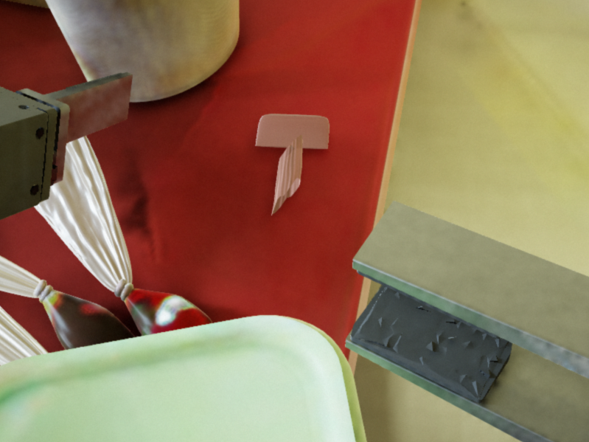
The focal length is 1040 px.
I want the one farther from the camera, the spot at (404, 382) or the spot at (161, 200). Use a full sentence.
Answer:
Of the spot at (404, 382) and the spot at (161, 200), the one sitting further away is the spot at (404, 382).
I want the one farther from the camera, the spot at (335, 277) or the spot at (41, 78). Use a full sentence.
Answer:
Of the spot at (335, 277) and the spot at (41, 78), the one sitting further away is the spot at (41, 78).
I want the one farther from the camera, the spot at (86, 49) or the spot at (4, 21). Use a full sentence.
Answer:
Of the spot at (86, 49) and the spot at (4, 21), the one sitting further away is the spot at (4, 21).
